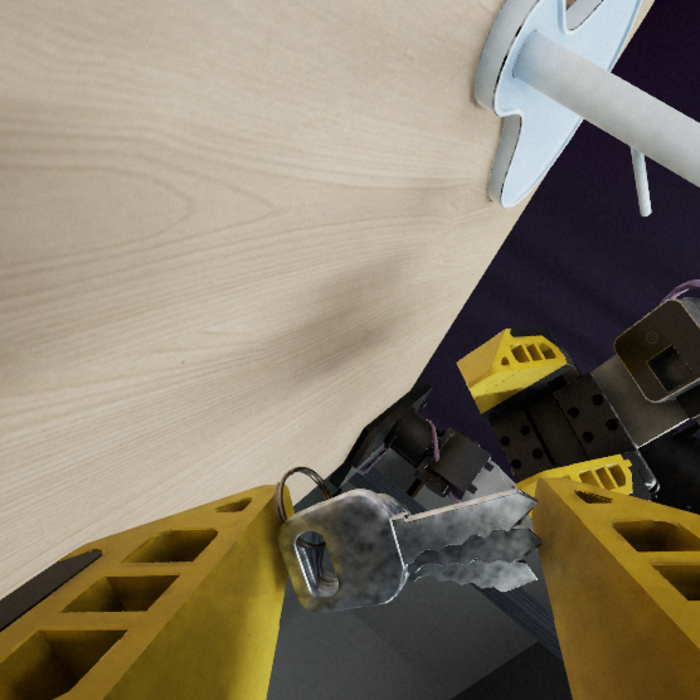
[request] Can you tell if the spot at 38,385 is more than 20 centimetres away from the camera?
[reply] no
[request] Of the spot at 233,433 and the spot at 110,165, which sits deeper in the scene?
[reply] the spot at 233,433
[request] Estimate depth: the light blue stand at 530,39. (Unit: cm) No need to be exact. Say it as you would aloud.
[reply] twenty-two centimetres
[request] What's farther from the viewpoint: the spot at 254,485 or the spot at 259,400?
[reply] the spot at 254,485
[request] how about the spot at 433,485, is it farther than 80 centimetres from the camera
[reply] no
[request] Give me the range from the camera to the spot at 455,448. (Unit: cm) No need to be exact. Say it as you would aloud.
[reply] fifty-eight centimetres
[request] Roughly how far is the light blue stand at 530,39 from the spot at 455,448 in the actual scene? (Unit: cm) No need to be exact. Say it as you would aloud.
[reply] forty-six centimetres
